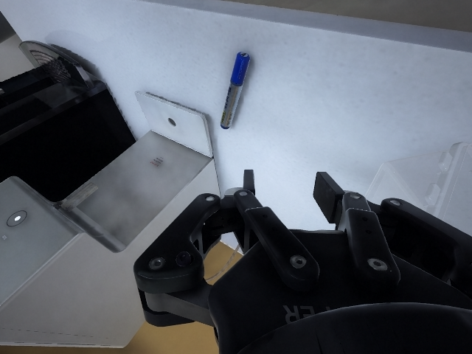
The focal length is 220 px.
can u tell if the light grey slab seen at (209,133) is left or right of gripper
Left.
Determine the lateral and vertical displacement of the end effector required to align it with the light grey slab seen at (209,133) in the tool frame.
Left 95 mm, then down 21 mm.
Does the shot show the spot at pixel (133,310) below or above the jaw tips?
Below.
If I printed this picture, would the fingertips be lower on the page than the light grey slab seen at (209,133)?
Yes.
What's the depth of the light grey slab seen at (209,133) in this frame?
416 mm.
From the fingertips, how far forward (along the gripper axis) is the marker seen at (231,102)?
176 mm.
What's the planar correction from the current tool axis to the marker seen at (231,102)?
Left 47 mm, then up 41 mm.
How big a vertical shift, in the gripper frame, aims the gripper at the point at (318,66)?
Up 85 mm.
